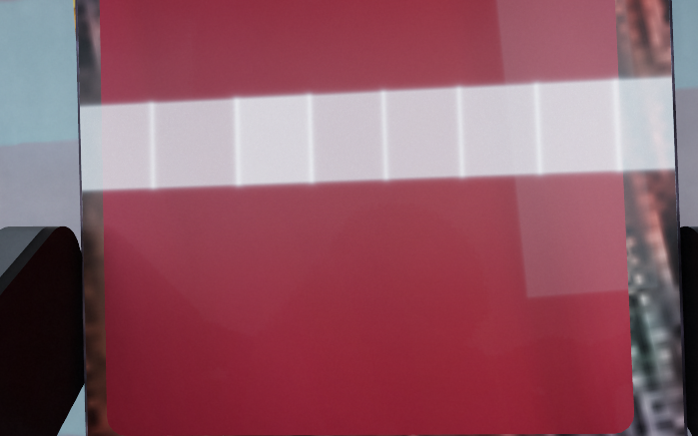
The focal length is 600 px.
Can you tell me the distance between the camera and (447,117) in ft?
0.250

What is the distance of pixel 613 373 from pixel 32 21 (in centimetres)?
17.0

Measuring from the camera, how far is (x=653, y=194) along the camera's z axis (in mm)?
74

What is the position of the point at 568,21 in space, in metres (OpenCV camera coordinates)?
(0.028, -0.025, 0.075)

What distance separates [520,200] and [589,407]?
0.027 meters

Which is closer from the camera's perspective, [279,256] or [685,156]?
[279,256]

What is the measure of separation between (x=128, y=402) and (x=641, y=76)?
0.255 ft

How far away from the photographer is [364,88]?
0.077 meters

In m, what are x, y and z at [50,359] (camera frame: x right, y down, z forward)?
(-0.035, 0.017, 0.073)

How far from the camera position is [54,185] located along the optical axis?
168mm

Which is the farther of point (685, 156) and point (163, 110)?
point (685, 156)

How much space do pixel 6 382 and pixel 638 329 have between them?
0.072 meters

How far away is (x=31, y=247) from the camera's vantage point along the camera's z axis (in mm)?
70

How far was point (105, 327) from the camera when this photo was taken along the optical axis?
8.1 cm

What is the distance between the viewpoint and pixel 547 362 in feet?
0.246

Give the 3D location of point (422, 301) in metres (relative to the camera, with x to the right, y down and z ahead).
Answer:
(0.009, 0.011, 0.077)

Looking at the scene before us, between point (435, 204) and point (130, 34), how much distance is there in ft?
0.152

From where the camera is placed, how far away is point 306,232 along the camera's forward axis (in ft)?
0.256

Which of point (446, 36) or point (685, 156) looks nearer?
point (446, 36)

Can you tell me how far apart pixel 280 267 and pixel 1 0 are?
0.143m

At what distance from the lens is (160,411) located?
0.080 m
